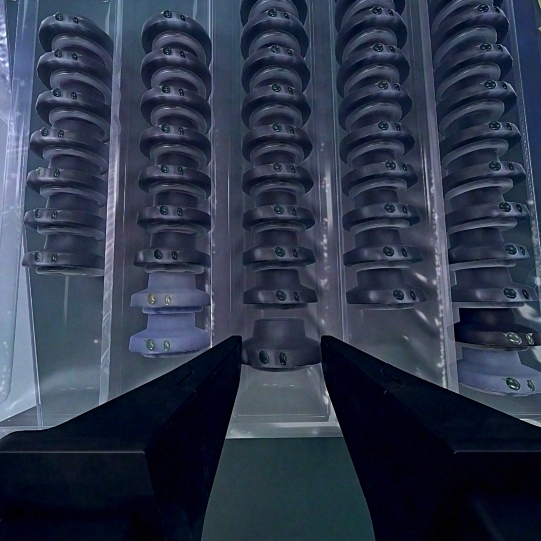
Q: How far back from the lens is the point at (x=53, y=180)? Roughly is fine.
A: About 0.14 meters
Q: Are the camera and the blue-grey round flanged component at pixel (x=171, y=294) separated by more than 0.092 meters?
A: Yes
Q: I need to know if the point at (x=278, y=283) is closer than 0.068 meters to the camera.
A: No
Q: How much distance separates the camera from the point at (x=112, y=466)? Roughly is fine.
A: About 0.04 meters
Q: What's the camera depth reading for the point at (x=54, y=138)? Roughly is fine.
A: About 0.14 meters
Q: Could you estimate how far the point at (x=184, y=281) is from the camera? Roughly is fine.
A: About 0.14 meters
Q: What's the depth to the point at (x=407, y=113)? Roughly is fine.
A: About 0.16 meters
